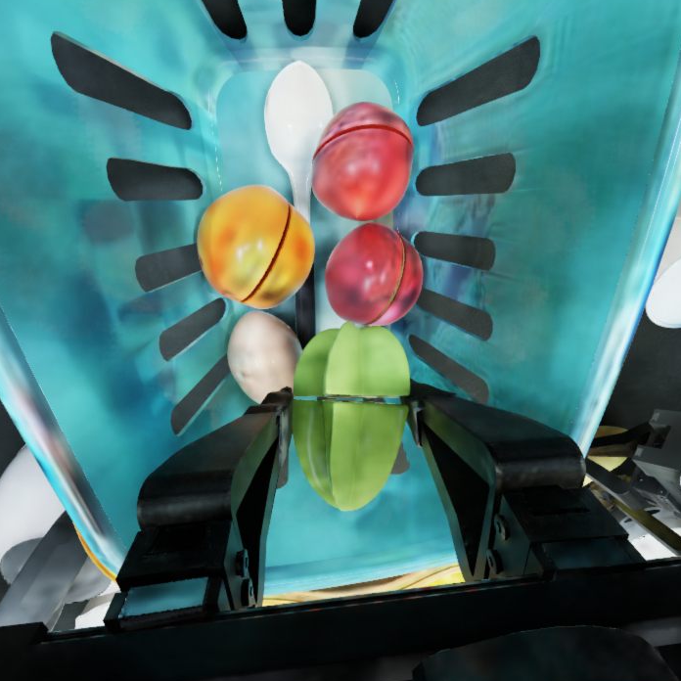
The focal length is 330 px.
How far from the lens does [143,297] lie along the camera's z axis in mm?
132

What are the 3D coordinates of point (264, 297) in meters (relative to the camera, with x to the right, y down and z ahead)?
(-0.037, -0.020, 0.164)

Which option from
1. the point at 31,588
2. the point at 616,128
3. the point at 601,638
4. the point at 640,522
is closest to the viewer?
the point at 601,638

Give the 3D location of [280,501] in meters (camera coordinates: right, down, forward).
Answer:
(-0.029, 0.078, 0.159)

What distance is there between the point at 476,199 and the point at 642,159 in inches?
2.53

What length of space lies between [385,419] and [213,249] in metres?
0.10

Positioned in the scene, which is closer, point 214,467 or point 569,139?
point 214,467

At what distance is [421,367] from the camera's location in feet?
0.70

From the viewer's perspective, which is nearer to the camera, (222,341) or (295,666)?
(295,666)

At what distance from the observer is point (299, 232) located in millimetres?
161

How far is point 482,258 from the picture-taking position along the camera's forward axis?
0.22m

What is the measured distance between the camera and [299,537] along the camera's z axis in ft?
0.47

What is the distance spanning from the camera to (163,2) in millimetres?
127

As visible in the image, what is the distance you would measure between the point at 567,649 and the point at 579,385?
0.09m

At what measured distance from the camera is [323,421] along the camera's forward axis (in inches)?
5.40

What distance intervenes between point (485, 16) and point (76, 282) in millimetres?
168

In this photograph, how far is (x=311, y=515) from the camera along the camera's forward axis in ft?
0.50
